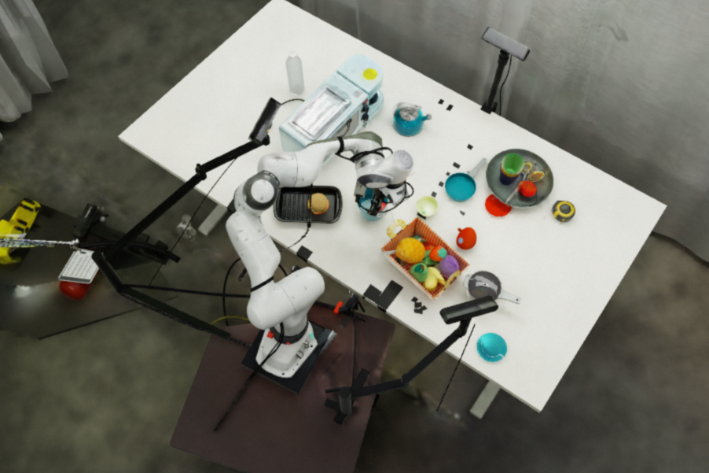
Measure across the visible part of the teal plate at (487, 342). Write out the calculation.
Actual span ≈ 10.3 cm
Edges: (476, 347), (506, 347)
Apparent span = 506 − 476 = 30 px
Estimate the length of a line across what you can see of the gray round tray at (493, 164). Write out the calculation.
Actual span ≈ 24.4 cm
Edges: (485, 178), (553, 178)
Apparent span = 553 − 485 = 68 px
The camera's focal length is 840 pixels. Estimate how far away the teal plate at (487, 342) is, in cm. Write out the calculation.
Depth = focal length × actual span ÷ apparent span = 840 × 10.3 ÷ 30 = 288.4 cm
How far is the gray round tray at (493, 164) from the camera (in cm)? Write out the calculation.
Depth = focal length × actual span ÷ apparent span = 840 × 24.4 ÷ 68 = 301.4 cm
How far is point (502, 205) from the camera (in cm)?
309.7
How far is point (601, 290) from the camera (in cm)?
293.4
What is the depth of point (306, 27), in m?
3.504
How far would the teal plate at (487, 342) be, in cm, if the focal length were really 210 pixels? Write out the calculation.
Depth = focal length × actual span ÷ apparent span = 210 × 10.3 ÷ 30 = 72.1 cm
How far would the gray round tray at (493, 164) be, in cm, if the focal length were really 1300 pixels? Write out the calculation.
Depth = focal length × actual span ÷ apparent span = 1300 × 24.4 ÷ 68 = 466.5 cm
